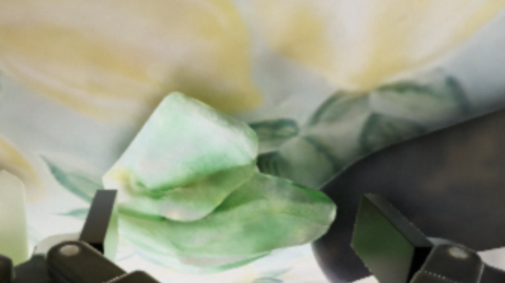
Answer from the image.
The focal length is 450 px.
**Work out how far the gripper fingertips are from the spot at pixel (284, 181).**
0.9 inches.

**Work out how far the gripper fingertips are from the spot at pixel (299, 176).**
1.8 inches.

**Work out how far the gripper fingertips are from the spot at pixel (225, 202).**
0.4 inches.

